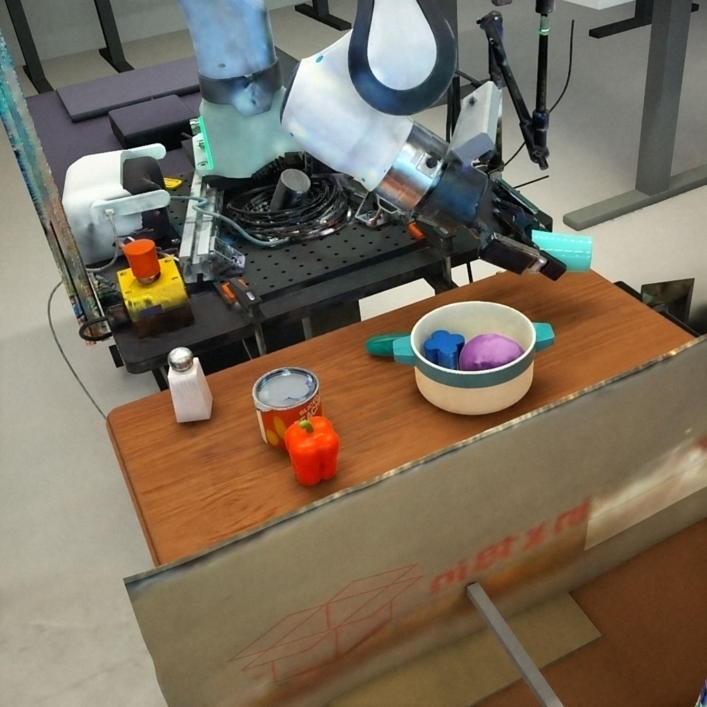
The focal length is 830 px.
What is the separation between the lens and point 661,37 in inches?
95.89

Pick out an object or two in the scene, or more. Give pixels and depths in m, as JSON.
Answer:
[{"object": "cream pot", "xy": [473, 316], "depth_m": 0.891}, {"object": "coiled black cable", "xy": [263, 225], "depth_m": 1.134}, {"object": "turquoise cup", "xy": [580, 251], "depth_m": 0.912}, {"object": "yellow box", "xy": [157, 298], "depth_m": 0.997}]

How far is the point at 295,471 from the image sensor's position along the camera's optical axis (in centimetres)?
77.7

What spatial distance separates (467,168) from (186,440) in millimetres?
409

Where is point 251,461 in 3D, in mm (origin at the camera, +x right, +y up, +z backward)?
(-99, -105, -807)

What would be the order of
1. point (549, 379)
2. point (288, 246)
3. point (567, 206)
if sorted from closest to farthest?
point (549, 379) → point (288, 246) → point (567, 206)

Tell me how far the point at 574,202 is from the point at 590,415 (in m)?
2.33

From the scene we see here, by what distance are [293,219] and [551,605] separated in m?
0.61

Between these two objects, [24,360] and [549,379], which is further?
[24,360]

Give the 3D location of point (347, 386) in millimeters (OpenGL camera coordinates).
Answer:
(-6, -36, -885)

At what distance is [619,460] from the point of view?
685 mm

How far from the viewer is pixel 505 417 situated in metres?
0.82

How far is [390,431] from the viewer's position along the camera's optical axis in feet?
2.69

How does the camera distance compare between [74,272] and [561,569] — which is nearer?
[561,569]

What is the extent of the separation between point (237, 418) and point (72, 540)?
107.4 cm

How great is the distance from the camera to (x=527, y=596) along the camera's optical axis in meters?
0.76

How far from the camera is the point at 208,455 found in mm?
820

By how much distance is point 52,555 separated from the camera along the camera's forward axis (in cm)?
173.7
